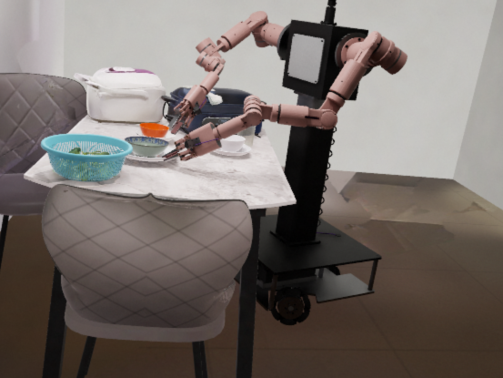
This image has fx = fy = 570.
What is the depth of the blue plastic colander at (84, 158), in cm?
162.8
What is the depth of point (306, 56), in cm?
227.5
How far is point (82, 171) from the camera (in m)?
1.665
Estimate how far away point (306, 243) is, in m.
2.507
